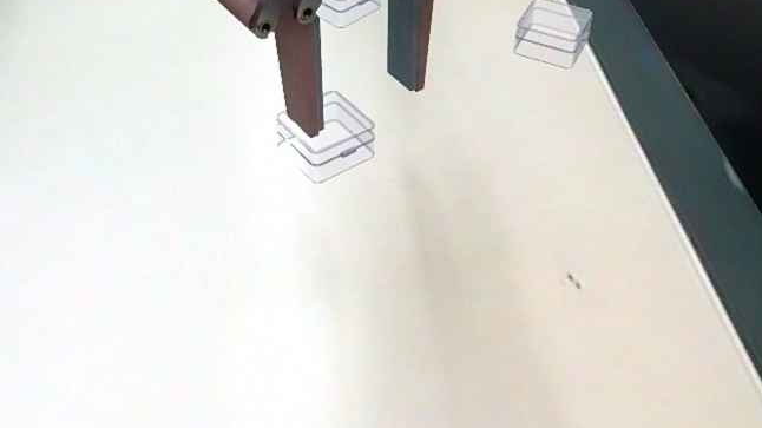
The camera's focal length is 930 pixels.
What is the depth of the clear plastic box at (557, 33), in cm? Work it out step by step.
Actual size ≈ 4.2 cm
Edges: (517, 22), (587, 42)
Size in the image = √((587 - 517)² + (42 - 22)²) = 73 px
Depth = focal length × actual size / size in the image = 930 × 4.2 / 73 = 53.5 cm
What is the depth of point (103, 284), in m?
0.39
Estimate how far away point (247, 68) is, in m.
0.52
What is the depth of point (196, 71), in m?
0.52
